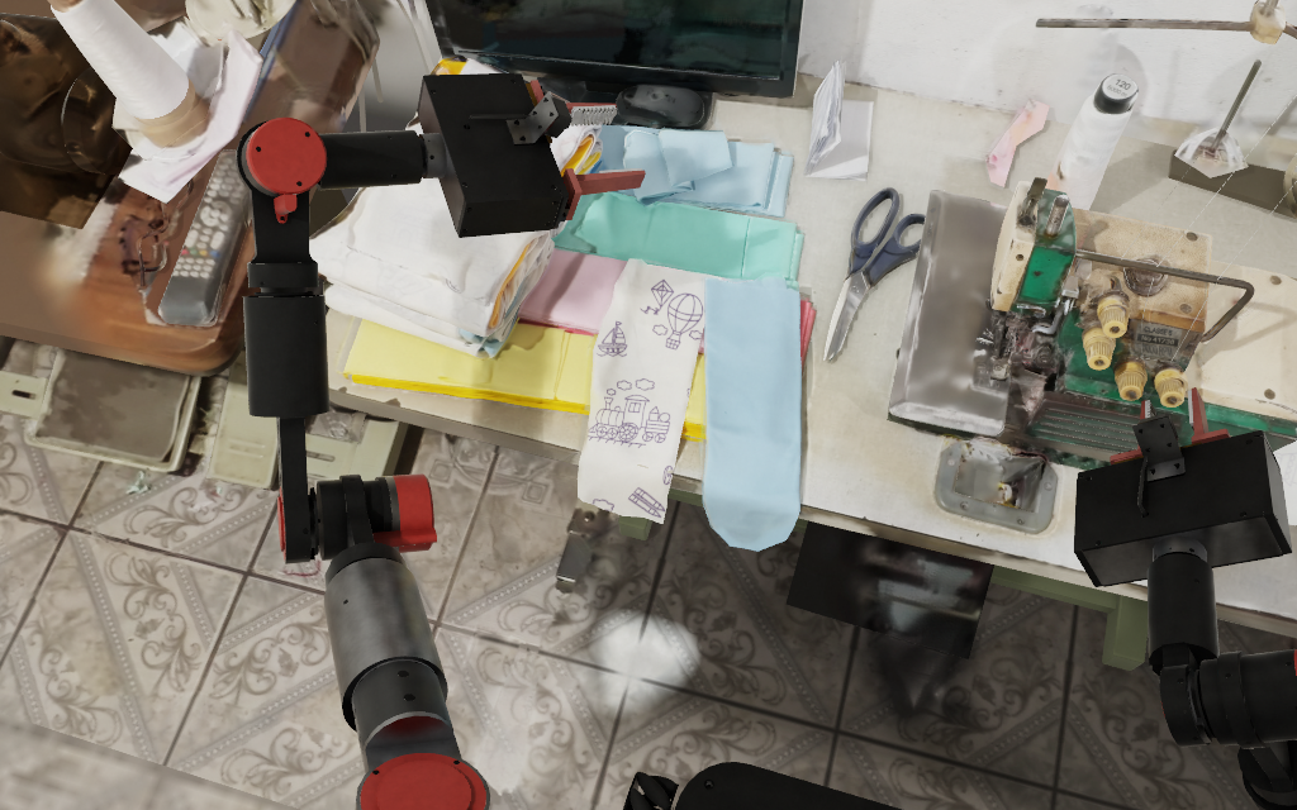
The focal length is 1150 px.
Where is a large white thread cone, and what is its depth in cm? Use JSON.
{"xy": [129, 72], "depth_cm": 107.5}
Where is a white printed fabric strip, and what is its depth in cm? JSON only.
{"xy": [640, 328], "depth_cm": 116.9}
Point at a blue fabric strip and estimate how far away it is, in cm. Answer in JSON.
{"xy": [742, 398], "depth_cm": 113.4}
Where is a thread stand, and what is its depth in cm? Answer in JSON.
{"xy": [1260, 193], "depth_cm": 120.1}
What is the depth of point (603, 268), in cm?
120.3
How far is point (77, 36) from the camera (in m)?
1.02
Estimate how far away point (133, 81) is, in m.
1.08
